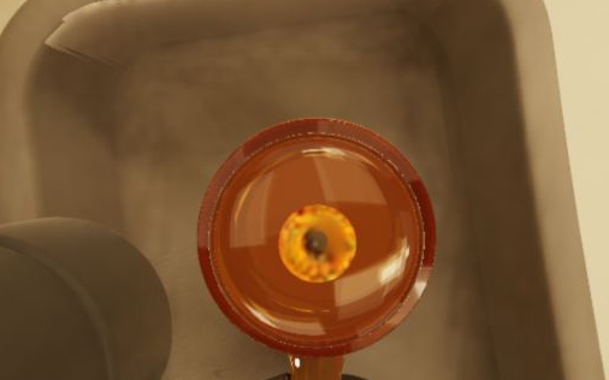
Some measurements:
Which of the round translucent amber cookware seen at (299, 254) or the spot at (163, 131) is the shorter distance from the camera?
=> The round translucent amber cookware seen at (299, 254).
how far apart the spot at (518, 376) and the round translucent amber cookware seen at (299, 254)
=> Approx. 10.0cm.
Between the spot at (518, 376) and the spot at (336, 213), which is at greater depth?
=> The spot at (518, 376).
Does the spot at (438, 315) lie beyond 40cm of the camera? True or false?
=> False.
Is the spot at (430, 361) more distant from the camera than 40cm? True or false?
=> False.
